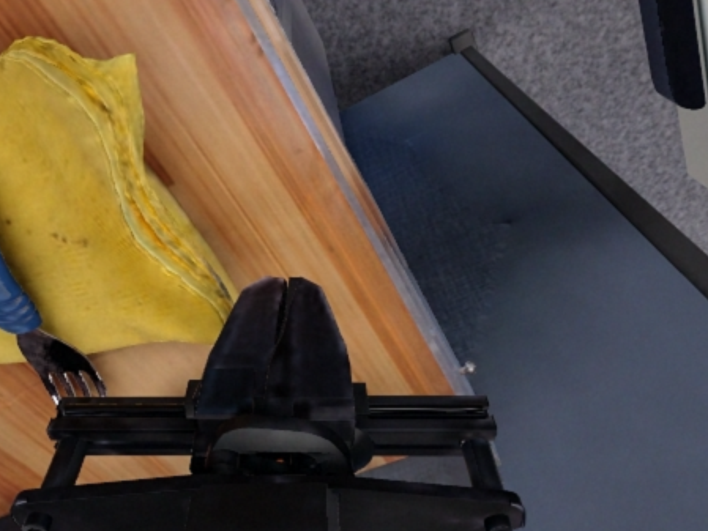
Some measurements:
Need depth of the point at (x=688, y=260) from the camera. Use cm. 33.1 centimeters
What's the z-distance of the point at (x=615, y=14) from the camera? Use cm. 74.7 centimeters
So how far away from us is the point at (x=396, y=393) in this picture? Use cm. 24.3 centimeters
